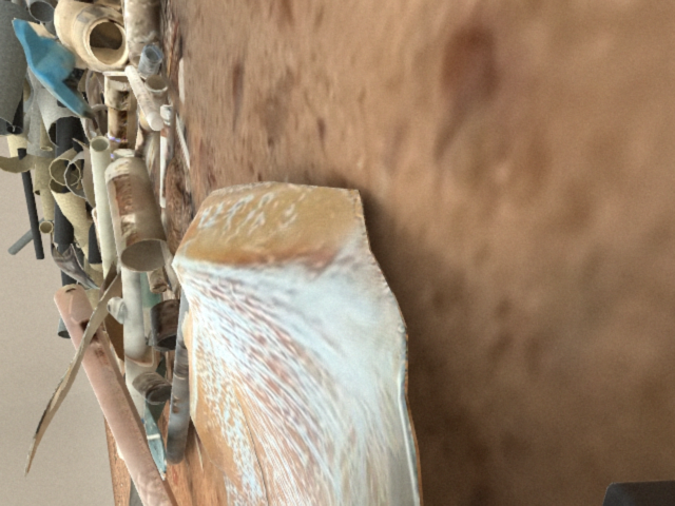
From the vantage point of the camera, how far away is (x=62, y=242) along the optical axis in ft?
3.442

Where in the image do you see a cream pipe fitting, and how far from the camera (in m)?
(72, 53), 0.553 m

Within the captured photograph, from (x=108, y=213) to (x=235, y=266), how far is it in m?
0.533

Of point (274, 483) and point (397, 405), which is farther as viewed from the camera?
point (274, 483)

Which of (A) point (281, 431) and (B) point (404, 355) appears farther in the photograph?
(A) point (281, 431)

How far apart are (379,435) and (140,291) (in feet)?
1.765

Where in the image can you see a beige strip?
[74,367]

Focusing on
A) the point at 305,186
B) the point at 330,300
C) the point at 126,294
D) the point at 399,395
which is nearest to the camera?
the point at 399,395

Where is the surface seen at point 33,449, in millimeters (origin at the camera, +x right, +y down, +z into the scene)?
(-271, 175, 408)

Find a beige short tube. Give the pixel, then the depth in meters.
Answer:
(145, 252), 0.494 meters

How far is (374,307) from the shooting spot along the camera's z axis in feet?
0.376

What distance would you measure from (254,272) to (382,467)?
8.4cm

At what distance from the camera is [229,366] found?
22.3cm

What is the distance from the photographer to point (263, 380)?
0.592ft

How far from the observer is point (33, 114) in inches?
40.93

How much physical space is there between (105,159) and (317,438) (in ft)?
1.641

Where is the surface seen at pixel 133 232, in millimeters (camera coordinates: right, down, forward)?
(-200, -20, 449)

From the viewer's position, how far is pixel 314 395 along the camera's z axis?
14.1cm

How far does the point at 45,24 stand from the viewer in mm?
911

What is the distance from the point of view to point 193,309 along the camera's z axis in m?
0.226
